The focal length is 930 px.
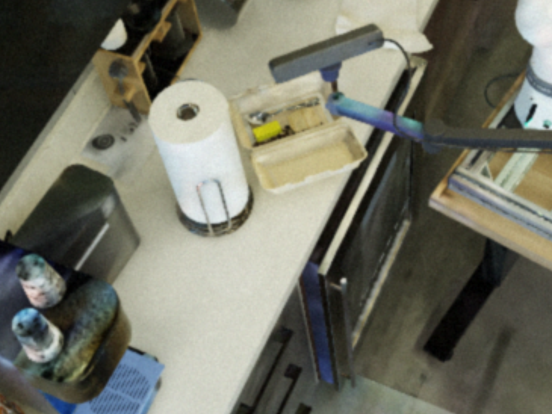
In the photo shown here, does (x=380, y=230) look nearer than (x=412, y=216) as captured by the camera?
Yes

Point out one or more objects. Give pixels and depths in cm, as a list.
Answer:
- beige takeout container (322, 151): 199.6 cm
- dark appliance (106, 262): 186.4 cm

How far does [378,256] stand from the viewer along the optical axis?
96.95 inches

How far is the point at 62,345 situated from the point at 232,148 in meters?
0.509

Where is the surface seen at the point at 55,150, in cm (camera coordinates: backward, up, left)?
(-202.4, 12.3, 48.0)

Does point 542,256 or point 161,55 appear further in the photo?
point 161,55

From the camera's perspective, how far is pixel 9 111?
50.84 inches

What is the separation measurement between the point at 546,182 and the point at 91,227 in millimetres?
918

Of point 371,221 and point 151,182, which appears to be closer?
point 151,182

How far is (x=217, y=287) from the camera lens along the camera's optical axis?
189.0 cm

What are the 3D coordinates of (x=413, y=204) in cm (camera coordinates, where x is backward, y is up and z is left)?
(-264.8, 0.6, -38.9)

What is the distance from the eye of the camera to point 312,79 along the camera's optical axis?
2103 mm

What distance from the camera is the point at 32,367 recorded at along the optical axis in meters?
1.485

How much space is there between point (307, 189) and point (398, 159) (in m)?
0.387

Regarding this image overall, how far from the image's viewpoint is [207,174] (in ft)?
5.819

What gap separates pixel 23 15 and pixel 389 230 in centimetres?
142.1

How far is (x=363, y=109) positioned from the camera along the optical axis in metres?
1.459

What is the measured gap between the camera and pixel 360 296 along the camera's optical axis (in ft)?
7.924
